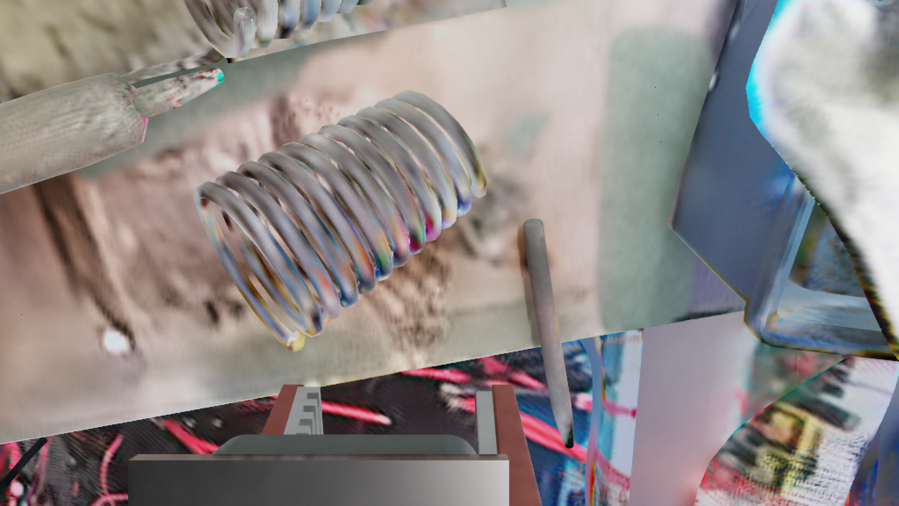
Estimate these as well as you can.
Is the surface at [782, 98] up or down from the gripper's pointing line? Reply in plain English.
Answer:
To aim directly at the surface at [782, 98], the end effector must shift, in its own frame, up.
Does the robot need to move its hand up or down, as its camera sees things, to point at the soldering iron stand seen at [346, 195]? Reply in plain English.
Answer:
It has to go up to point at the soldering iron stand seen at [346, 195].
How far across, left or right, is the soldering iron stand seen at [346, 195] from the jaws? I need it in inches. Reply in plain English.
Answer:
0.5in to the left, approximately.
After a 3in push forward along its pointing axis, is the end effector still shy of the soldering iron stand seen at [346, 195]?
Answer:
no
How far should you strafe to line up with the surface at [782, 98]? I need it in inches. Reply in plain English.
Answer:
My estimate is 3.0in to the right.
